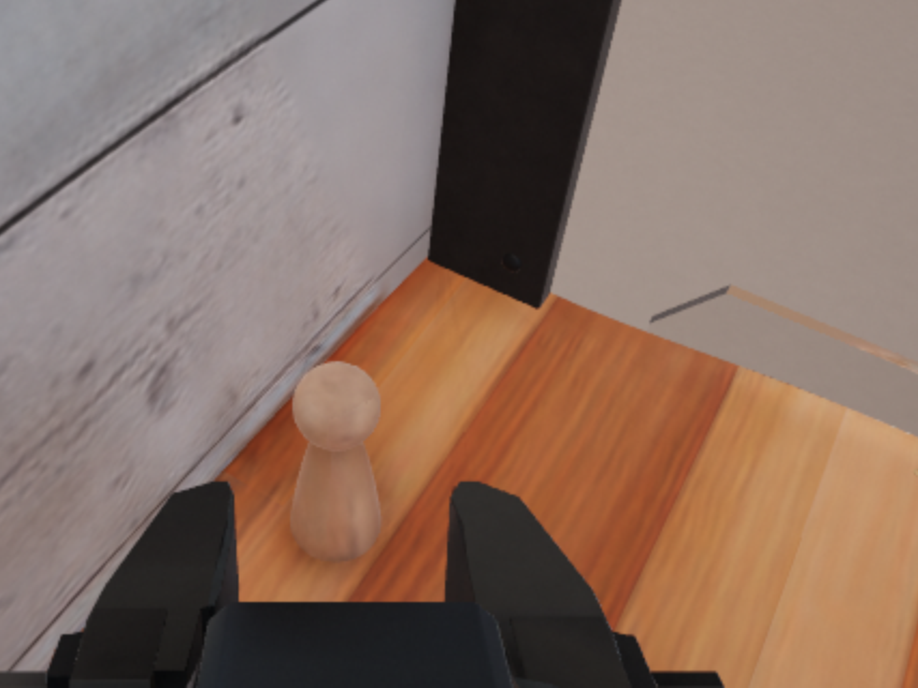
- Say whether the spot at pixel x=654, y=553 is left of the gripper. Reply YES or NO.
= NO
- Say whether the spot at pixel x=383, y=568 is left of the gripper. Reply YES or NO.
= NO
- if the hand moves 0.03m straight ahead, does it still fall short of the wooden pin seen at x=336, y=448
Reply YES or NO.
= YES
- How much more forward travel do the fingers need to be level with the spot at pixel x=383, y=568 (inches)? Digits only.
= 2.4
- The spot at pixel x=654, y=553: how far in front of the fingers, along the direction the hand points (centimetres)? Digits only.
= 6.6
